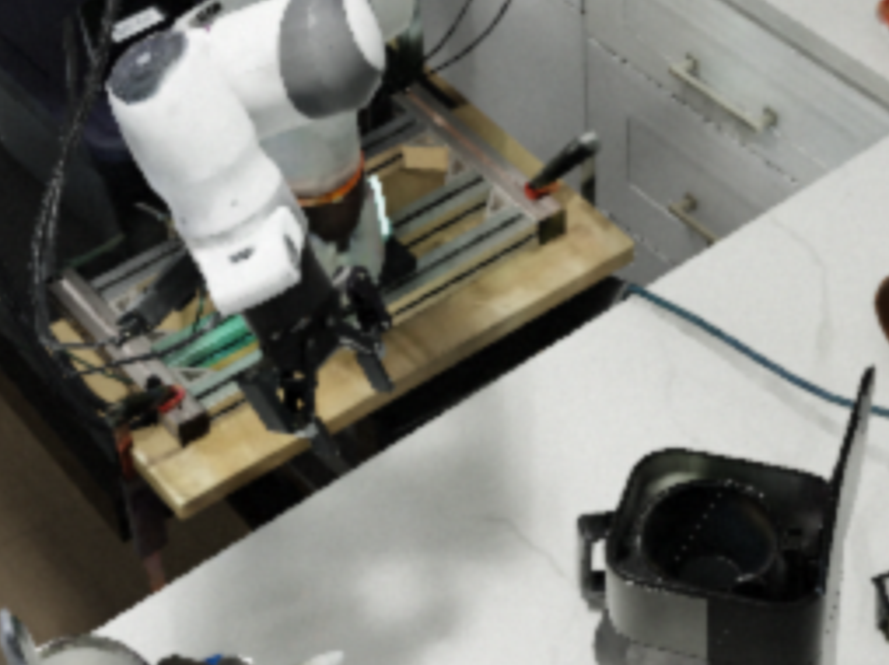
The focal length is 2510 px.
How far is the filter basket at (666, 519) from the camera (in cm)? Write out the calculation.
Actual size ≈ 11.5 cm
Edges: (634, 537), (780, 537)
Size in the image = 780 - 634 = 146 px
Depth = focal length × actual size / size in the image = 2510 × 11.5 / 146 = 197.7 cm
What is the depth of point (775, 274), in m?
2.451
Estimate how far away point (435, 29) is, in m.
3.416
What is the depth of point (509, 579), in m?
2.248
